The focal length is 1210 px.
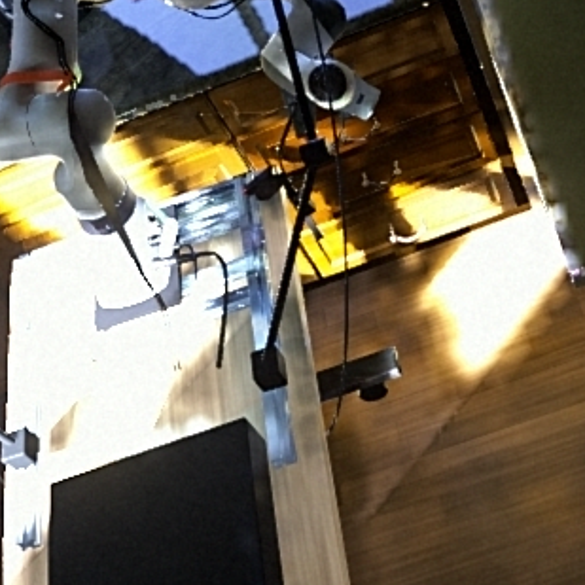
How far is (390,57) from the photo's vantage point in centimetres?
252.1

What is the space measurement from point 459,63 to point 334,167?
0.389 metres

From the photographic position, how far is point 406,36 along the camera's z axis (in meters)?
2.482

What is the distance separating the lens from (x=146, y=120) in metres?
2.571

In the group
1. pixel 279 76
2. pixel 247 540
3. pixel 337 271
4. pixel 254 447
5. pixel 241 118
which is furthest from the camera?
pixel 337 271

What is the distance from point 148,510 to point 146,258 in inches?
20.21

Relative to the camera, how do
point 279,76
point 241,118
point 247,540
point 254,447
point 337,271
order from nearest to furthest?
point 247,540
point 254,447
point 279,76
point 241,118
point 337,271

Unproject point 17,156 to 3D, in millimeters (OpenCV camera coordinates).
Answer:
(-470, -235, 2120)

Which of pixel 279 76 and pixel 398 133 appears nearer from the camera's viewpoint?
pixel 279 76

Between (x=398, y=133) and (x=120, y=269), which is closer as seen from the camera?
(x=120, y=269)

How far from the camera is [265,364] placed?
204.4 cm

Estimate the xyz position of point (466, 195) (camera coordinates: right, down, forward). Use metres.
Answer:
(0.423, -0.235, 2.909)

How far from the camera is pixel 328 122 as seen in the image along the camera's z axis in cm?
264.9

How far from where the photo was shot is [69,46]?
6.982ft

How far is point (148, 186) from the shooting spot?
272.3 cm

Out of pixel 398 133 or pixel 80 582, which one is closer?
pixel 80 582

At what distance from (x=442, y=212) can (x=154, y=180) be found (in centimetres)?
71.5

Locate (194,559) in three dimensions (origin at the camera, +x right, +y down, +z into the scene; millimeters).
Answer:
(-149, 407, 1868)

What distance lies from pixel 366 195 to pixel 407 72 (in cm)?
38.5

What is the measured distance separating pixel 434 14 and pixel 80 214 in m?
0.824

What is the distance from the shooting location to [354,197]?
112.42 inches

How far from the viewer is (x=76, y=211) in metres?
2.229

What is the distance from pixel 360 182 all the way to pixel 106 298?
0.770 metres
